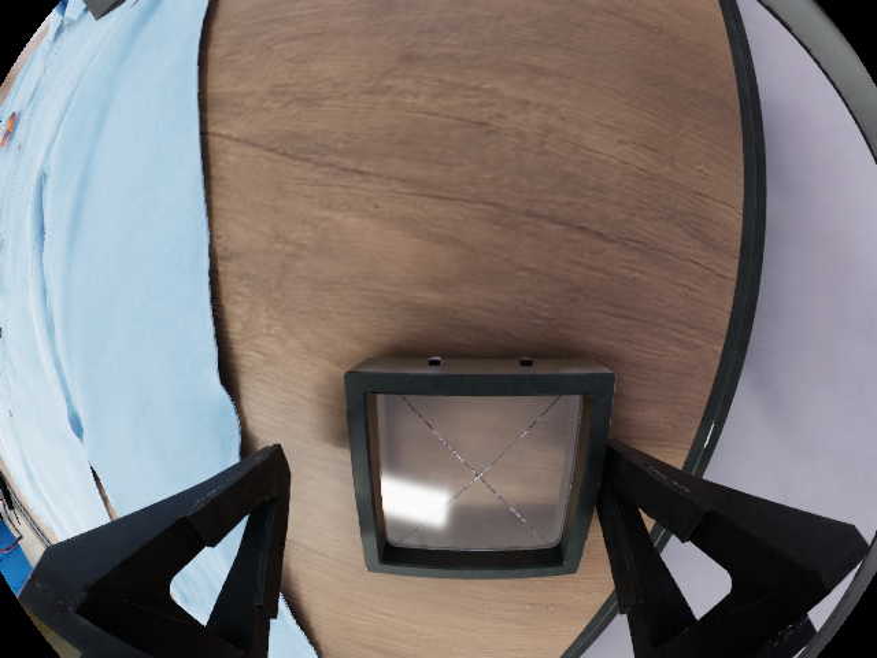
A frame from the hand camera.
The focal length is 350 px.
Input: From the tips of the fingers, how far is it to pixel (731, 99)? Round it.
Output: Around 18 cm to pixel (731, 99).
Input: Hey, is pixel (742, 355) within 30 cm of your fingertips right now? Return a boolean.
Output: True
